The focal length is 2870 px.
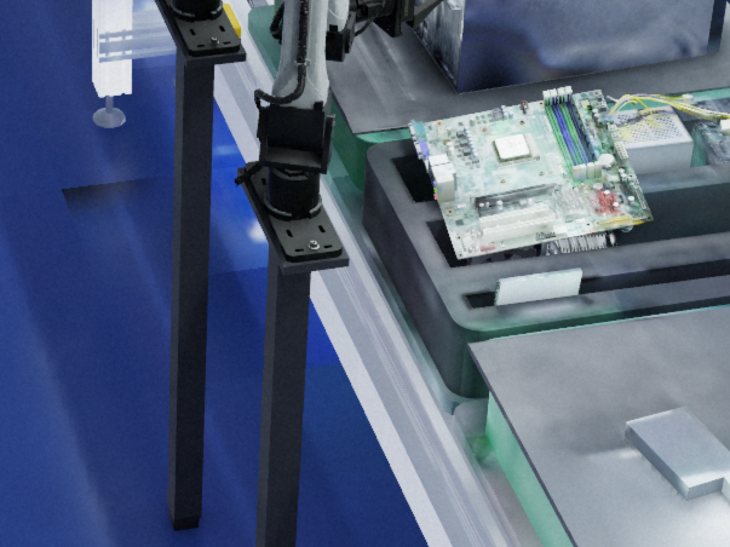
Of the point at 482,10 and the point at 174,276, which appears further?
the point at 174,276

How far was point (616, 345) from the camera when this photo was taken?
3297 millimetres

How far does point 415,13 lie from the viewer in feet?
11.781

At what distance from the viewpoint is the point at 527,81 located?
12.246ft

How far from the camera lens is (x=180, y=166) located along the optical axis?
391.3 centimetres

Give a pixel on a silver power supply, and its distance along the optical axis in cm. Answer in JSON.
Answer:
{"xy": [650, 134], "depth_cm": 360.5}

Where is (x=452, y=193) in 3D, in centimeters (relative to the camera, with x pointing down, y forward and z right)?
(-9.8, 350.3, 10.6)

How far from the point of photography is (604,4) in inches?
145.76

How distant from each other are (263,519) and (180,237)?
469 millimetres

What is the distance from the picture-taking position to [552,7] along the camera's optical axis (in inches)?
144.73

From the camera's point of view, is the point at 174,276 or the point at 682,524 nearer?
the point at 682,524

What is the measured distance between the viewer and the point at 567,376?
324.6 centimetres

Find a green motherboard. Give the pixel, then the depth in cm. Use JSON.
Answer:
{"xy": [498, 157], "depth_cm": 355.5}

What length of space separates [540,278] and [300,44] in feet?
1.284

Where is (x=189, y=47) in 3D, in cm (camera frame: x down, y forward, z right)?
(-29.3, 371.1, -22.7)

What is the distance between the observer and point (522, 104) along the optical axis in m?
3.618

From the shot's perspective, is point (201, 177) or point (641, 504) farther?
point (201, 177)

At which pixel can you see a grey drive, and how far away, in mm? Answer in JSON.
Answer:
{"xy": [676, 448], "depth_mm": 3124}

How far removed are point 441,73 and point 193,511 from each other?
899mm

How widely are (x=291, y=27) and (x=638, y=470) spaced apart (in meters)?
0.654
